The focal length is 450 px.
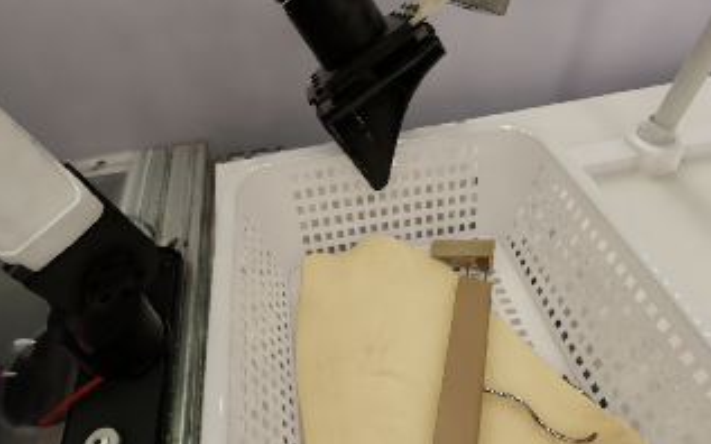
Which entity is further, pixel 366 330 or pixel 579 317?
pixel 366 330

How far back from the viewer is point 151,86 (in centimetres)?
52.0

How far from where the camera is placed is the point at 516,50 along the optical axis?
57.0cm

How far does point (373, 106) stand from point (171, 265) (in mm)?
233

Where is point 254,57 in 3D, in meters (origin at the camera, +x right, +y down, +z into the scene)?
(-0.115, -0.186, 0.518)

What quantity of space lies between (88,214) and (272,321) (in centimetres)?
14.3

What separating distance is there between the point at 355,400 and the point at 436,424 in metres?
0.058

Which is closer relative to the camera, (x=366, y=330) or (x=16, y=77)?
(x=366, y=330)

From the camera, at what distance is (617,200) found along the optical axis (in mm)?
460

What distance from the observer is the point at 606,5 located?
1.801 feet

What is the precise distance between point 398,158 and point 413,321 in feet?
0.442

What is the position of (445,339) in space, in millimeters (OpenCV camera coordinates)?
(69, 91, 348)

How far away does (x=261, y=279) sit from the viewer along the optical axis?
33.6 centimetres

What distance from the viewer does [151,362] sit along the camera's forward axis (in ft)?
1.121

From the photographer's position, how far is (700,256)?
0.406m

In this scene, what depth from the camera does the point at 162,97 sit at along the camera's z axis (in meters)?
0.532

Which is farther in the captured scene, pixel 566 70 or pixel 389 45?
pixel 566 70
